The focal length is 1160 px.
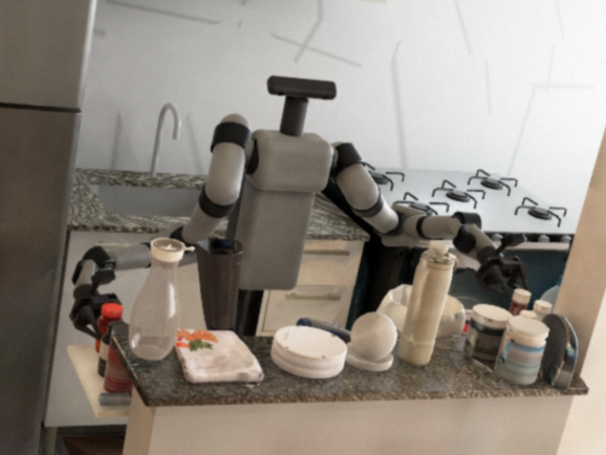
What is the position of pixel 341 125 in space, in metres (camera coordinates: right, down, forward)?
(0.137, -0.366, 4.148)

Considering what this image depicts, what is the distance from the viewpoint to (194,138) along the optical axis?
155.55 inches

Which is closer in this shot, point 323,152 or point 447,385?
point 447,385

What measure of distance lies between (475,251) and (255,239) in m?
0.545

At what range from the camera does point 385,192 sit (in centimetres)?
392.8

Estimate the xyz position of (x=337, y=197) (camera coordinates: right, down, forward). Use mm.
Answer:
(118, -103, 4015)

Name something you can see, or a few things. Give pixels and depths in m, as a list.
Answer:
- beige thermos bottle (413, 330): 2.514 m
- clear bottle (156, 319): 2.284 m
- folded white towel (209, 349): 2.386 m

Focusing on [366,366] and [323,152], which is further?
[323,152]

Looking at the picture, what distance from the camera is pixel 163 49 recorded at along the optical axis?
3789 mm

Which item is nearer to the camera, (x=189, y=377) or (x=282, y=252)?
(x=189, y=377)

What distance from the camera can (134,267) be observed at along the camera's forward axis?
2.838 metres

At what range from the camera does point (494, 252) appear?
281.4cm

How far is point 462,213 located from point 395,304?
1.055 feet

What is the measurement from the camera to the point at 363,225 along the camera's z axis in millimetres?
3851

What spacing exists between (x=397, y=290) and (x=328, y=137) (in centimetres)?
140.2

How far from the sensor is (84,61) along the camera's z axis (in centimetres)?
296.1

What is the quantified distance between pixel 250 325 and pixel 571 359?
0.948 meters

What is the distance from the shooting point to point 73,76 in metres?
2.963
